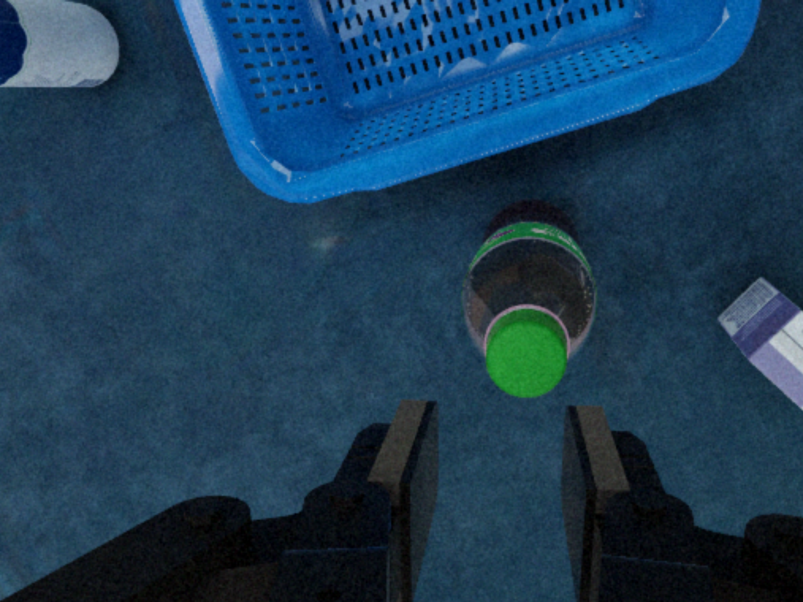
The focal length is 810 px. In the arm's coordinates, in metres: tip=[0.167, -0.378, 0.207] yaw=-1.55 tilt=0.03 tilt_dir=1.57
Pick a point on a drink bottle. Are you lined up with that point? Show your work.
Drink bottle: pixel (553, 273)
Going straight down, the gripper lands at: (521, 256)
Error right in the picture ≈ 0.014 m
Error up in the picture ≈ -0.005 m
Picture right, in the arm's axes = (cos(yaw), sin(yaw)) = (cos(-1.55), sin(-1.55)) = (0.021, -1.000)
Picture up, in the arm's axes = (-sin(yaw), cos(yaw)) = (1.000, 0.021)
Move = error right × picture right + error up × picture up = 0.014 × (0.021, -1.000) + (-0.005) × (1.000, 0.021) = (-0.005, -0.014) m
Goal = tip + move = (0.167, -0.378) + (-0.005, -0.014) = (0.162, -0.392) m
Length of the move = √((-0.005)² + (-0.014)²) = 0.015 m
Lined up (within 0.02 m)? 0.015 < 0.02, so yes
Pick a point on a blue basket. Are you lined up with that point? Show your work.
Blue basket: pixel (306, 132)
Going straight down, the gripper lands at: (521, 256)
Error right in the picture ≈ -0.124 m
Error up in the picture ≈ 0.043 m
Picture right, in the arm's axes = (cos(yaw), sin(yaw)) = (cos(-1.55), sin(-1.55)) = (0.021, -1.000)
Picture up, in the arm's axes = (-sin(yaw), cos(yaw)) = (1.000, 0.021)
Move = error right × picture right + error up × picture up = -0.124 × (0.021, -1.000) + 0.043 × (1.000, 0.021) = (0.040, 0.125) m
Goal = tip + move = (0.167, -0.378) + (0.040, 0.125) = (0.207, -0.253) m
Length of the move = √(0.040² + 0.125²) = 0.131 m
Lined up (within 0.02 m)? 0.131 ≥ 0.02, so no
